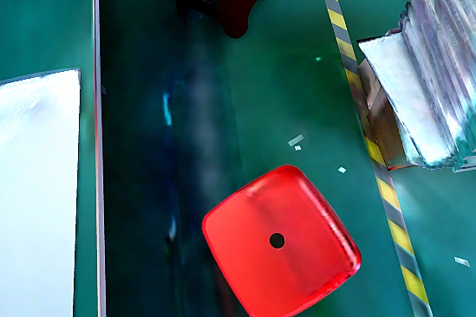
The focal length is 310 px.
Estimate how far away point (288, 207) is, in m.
0.742
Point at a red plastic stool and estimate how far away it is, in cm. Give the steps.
Location: (236, 250)
Opposite edges: (226, 280), (332, 209)
Size in pixels = sqrt((332 - 226)**2 + (280 - 209)**2) = 128 px
True size ~ 29.5 cm
Depth = focal length * true size / size in pixels = 310 * 29.5 / 128 = 71.4 cm
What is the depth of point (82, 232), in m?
0.478
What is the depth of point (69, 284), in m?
0.456
